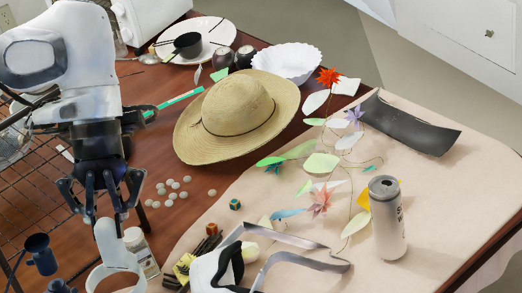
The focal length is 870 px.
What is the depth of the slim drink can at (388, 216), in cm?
152.2
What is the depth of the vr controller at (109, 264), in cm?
136.7
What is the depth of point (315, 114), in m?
1.991
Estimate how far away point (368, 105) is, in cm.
192.5
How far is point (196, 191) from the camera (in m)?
1.866
